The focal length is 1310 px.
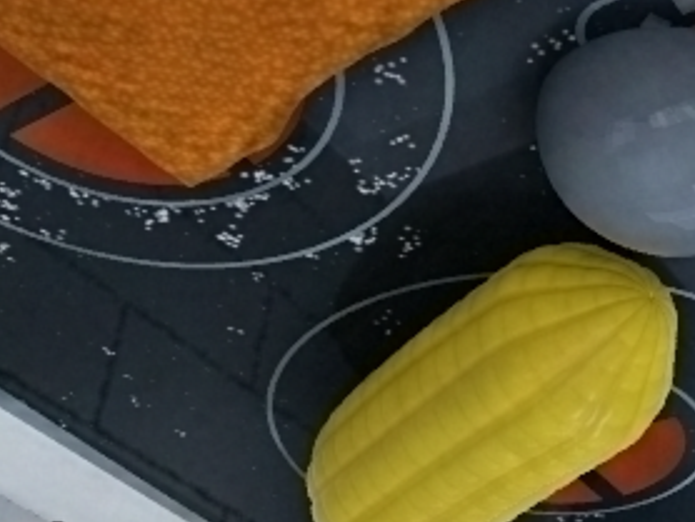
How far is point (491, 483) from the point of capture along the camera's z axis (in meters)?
0.19

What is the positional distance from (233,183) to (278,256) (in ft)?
0.06

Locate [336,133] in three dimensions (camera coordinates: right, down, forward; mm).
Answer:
(-1, -18, 182)

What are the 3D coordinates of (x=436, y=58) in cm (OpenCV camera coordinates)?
(1.1, -2.6, 16.8)

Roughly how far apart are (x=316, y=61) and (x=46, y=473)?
15.9cm

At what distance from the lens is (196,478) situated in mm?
273

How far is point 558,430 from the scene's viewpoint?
0.576 ft

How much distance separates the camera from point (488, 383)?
0.589 ft

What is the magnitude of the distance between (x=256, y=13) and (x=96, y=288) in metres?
0.08

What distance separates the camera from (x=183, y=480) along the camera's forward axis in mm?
275

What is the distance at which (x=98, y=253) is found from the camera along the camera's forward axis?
0.21 metres

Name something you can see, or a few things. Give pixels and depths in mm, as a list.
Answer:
- yellow corn (408,480): 201 mm

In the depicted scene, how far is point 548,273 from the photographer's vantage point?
181 mm

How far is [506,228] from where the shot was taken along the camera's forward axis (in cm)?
19.4
